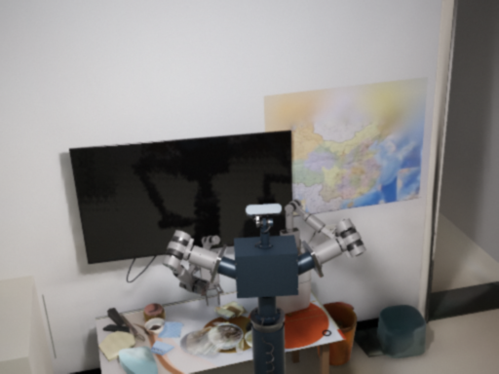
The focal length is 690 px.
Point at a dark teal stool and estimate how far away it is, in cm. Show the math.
Pixel: (395, 325)
Edge pixels: (389, 307), (389, 357)
Size in pixels = 357 − 307 = 50 px
Real size ≈ 30.4 cm
Depth = focal length × real size ÷ size in pixels = 690 × 30.4 ÷ 50 = 419.5 cm
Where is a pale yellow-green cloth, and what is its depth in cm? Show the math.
Pixel: (116, 339)
Edge pixels: (102, 353), (130, 334)
Size in pixels = √((130 − 102)² + (353 − 334)²) = 34 px
Real size ≈ 18.2 cm
Depth = focal length × real size ÷ size in pixels = 690 × 18.2 ÷ 34 = 369.4 cm
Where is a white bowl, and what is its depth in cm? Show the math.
Pixel: (154, 325)
Edge pixels: (145, 326), (164, 326)
Size in pixels = 164 − 145 = 19 px
Real size ≈ 10.1 cm
Depth = focal length × real size ÷ size in pixels = 690 × 10.1 ÷ 19 = 366.8 cm
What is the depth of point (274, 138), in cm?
355.8
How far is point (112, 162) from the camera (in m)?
3.371
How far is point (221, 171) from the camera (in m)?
3.554
